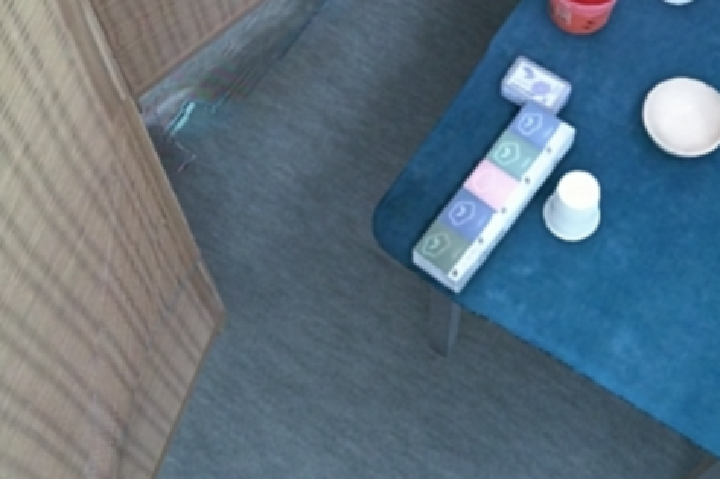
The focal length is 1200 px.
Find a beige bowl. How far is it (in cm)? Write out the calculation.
Pixel: (675, 110)
Opposite edges: (687, 77), (687, 156)
Apparent size = 156 − 77 = 79 px
True size ≈ 11.1 cm
Depth = focal length × true size ÷ apparent size = 1200 × 11.1 ÷ 79 = 168.6 cm
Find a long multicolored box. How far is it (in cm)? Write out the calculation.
Pixel: (455, 250)
Opposite edges: (432, 275), (555, 115)
Apparent size = √((555 − 432)² + (275 − 115)²) = 202 px
True size ≈ 28.2 cm
Depth = focal length × true size ÷ apparent size = 1200 × 28.2 ÷ 202 = 167.5 cm
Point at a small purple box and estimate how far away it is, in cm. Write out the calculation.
Pixel: (557, 90)
Opposite edges: (506, 73), (564, 105)
Apparent size = √((564 − 506)² + (105 − 73)²) = 66 px
True size ≈ 9.4 cm
Depth = focal length × true size ÷ apparent size = 1200 × 9.4 ÷ 66 = 170.9 cm
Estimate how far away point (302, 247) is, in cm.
240.8
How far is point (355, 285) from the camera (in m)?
2.372
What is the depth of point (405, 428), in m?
2.243
